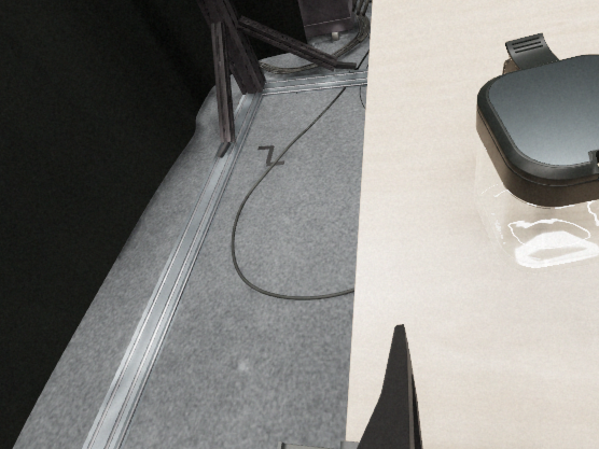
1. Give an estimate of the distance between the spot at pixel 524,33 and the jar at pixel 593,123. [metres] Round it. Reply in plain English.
Measured point to point, the spot at pixel 524,33 and the jar at pixel 593,123 are 0.23 m apart.
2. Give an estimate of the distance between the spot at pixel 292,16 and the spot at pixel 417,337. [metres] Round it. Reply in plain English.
Measured point to point, the spot at pixel 292,16 and the spot at pixel 417,337 are 1.51 m apart.
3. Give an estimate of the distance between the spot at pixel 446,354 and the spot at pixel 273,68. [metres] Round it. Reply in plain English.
Measured point to point, the spot at pixel 446,354 and the spot at pixel 273,68 are 1.52 m apart.
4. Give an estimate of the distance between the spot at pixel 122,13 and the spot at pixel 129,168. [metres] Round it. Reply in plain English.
Measured point to point, the spot at pixel 122,13 and the spot at pixel 129,168 are 0.48 m apart.
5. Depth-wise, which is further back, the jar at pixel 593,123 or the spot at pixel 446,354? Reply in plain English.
Comparing how far the jar at pixel 593,123 and the spot at pixel 446,354 are from the camera, the farther is the spot at pixel 446,354.
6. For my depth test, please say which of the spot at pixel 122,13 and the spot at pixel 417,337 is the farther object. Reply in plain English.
Of the spot at pixel 122,13 and the spot at pixel 417,337, the camera is farther from the spot at pixel 122,13.
